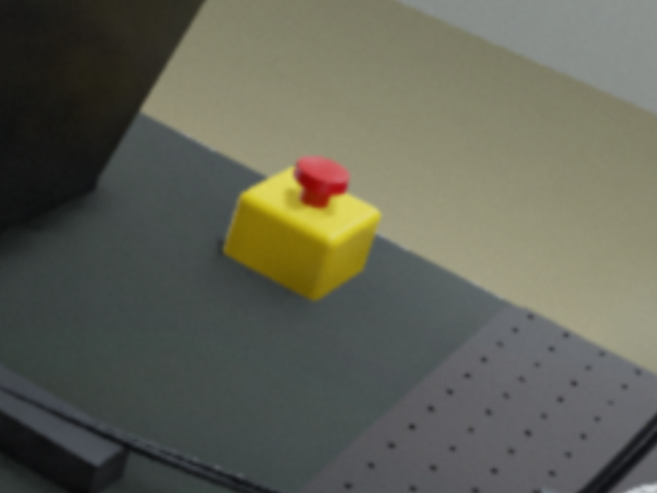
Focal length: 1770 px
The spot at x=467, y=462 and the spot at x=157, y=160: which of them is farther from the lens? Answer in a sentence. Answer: The spot at x=157, y=160 is farther.
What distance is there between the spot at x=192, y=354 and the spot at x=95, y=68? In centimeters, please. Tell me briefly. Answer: About 19.0 cm, straight-line.
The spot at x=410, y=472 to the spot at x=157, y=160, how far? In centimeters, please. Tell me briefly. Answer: Just about 40.2 cm.
